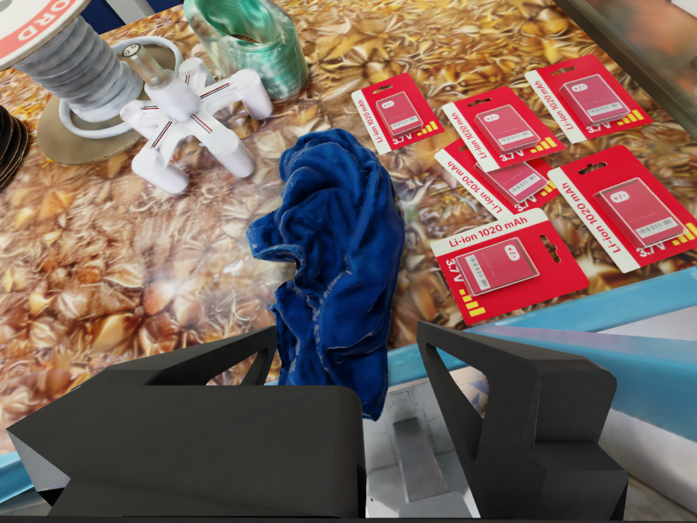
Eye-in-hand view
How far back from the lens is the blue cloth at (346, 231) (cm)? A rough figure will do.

The depth is 17 cm.

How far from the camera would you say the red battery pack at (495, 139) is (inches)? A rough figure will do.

Its depth is about 8 in.

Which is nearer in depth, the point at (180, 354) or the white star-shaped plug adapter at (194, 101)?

The point at (180, 354) is closer.

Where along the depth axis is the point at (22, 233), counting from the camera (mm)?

Its depth is about 276 mm.

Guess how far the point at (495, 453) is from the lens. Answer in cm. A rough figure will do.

The point at (495, 453) sits about 6 cm away.

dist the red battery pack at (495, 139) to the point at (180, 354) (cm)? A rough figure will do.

Around 29 cm.

